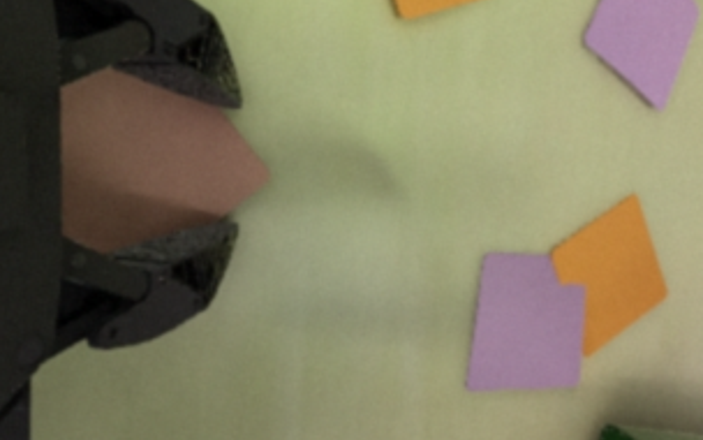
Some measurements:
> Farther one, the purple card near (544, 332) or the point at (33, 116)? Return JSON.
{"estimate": "purple card near (544, 332)"}
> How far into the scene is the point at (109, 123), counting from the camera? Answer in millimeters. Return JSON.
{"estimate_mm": 174}
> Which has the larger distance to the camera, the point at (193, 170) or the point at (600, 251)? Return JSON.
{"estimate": "point at (600, 251)"}
